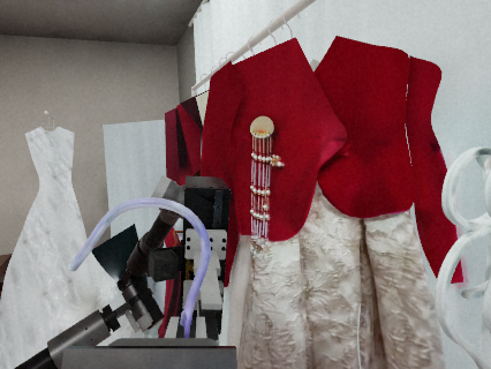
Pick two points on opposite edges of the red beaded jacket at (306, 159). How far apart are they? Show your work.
Physical size ≈ 51.6 cm
Edge pixels: (200, 164), (442, 154)
Apparent size = √((442 − 200)² + (164 − 154)²) = 242 px
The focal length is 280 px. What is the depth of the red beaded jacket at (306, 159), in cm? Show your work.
Distance = focal length × physical size / apparent size = 280 × 51.6 / 242 = 59.7 cm
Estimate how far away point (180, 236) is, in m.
0.860
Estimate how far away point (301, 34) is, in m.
1.127
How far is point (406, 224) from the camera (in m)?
0.573
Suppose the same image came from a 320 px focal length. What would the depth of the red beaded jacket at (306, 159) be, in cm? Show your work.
Distance = focal length × physical size / apparent size = 320 × 51.6 / 242 = 68.2 cm
